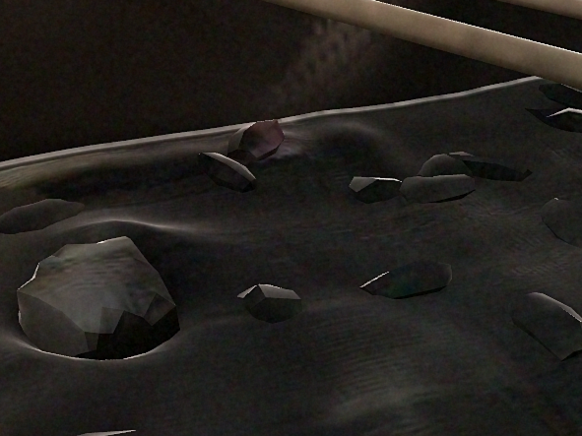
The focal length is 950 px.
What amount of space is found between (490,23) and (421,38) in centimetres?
12.8

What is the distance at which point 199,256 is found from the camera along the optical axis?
0.182m

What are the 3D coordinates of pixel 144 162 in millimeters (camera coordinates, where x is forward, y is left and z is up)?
(214, 33, 12)

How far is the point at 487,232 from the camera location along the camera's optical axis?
0.656ft

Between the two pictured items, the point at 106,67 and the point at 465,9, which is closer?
the point at 106,67

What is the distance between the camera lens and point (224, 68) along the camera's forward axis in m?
0.231

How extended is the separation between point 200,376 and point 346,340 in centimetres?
2.6

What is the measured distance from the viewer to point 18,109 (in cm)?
21.7

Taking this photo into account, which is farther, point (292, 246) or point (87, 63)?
point (87, 63)

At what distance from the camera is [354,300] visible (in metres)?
0.174

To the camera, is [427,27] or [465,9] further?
[465,9]

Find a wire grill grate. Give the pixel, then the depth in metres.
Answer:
(468, 39), 0.131 metres

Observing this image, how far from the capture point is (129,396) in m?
0.146

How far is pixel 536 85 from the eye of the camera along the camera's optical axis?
0.261 metres

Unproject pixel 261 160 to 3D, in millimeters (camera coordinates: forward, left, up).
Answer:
(218, 7, 13)

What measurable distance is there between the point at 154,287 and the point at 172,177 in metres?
0.054

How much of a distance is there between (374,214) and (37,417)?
0.300 feet

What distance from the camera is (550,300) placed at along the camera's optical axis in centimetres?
17.1
